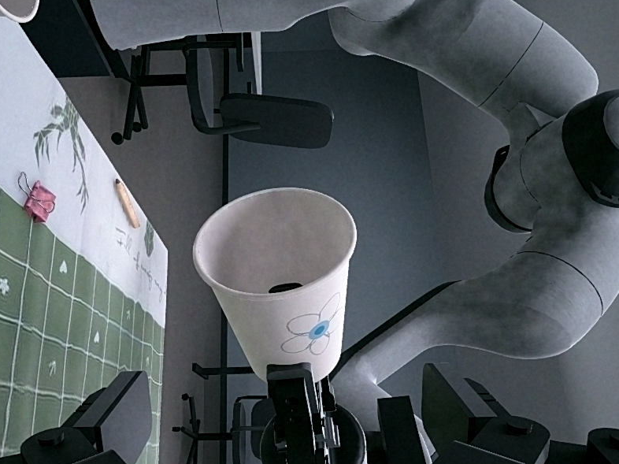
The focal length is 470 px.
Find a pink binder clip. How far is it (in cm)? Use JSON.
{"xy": [40, 198], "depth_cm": 42.1}
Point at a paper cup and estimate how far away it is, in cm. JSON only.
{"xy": [260, 222], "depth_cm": 24.4}
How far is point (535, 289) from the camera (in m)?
0.47
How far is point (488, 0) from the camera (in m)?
0.53
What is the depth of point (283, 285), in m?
0.27
